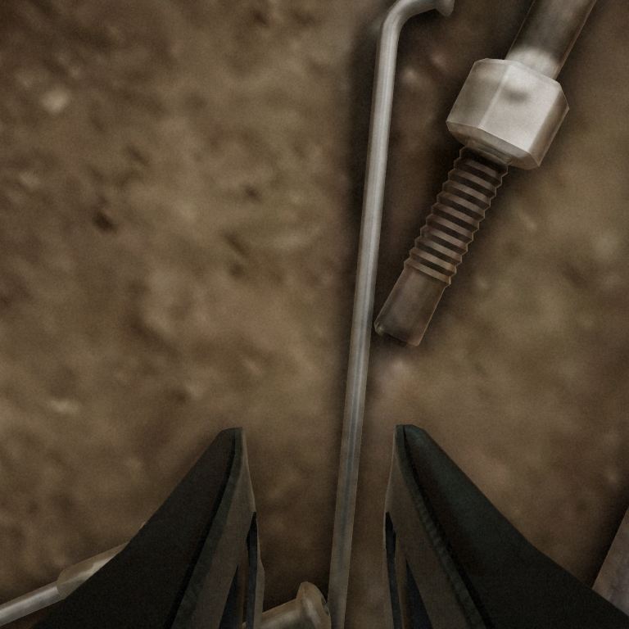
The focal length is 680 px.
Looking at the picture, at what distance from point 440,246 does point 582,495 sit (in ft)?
0.16

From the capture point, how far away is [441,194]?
3.91 inches

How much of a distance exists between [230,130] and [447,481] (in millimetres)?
61

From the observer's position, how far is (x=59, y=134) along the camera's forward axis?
10.5 cm

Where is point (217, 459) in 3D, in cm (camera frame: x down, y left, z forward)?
(1.8, 1.2, 8.7)

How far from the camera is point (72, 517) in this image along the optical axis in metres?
0.11

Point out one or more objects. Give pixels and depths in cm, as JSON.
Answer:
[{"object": "thin axle bolt", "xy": [525, 101], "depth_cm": 9.1}, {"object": "loose spoke", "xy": [370, 209], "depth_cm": 10.3}]

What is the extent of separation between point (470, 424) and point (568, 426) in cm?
1.6

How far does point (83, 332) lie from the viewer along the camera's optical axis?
0.356 feet

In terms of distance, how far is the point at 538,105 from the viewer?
0.300ft

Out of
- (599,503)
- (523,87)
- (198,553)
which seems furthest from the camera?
(599,503)

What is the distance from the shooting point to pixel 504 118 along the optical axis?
0.301ft

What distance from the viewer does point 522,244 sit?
10.8 centimetres

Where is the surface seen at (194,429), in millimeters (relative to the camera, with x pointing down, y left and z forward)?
(19, 19, 111)

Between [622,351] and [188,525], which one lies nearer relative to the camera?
[188,525]

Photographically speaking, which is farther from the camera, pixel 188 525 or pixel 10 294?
pixel 10 294

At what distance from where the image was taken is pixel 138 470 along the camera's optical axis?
11.1 centimetres

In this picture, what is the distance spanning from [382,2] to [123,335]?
2.56 inches
